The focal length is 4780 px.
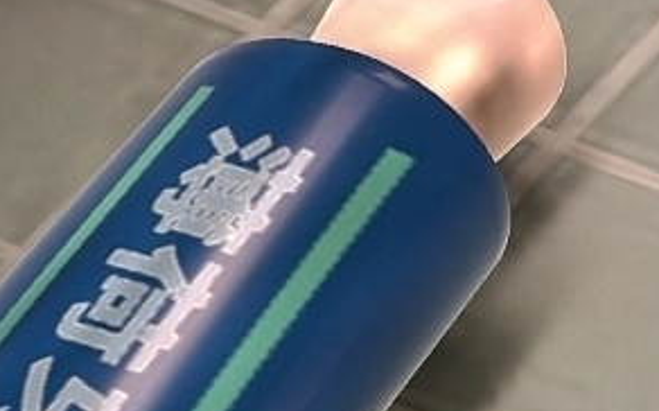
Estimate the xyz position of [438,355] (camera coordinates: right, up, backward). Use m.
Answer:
(0.011, -0.016, -0.495)

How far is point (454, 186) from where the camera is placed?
0.477 meters

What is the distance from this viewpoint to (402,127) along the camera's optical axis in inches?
18.77

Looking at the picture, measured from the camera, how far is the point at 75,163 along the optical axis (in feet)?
1.706

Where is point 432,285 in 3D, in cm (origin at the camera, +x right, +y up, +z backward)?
(1.0, -0.8, -47.3)

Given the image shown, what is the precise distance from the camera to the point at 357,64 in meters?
0.481

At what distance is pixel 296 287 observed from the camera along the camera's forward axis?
46.1 centimetres

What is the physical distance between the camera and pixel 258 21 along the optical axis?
1.769ft

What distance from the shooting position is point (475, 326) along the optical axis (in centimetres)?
49.8

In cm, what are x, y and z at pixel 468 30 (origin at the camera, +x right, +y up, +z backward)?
(1.4, 1.8, -49.6)

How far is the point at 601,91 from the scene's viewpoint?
52.8cm

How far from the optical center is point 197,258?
461 mm
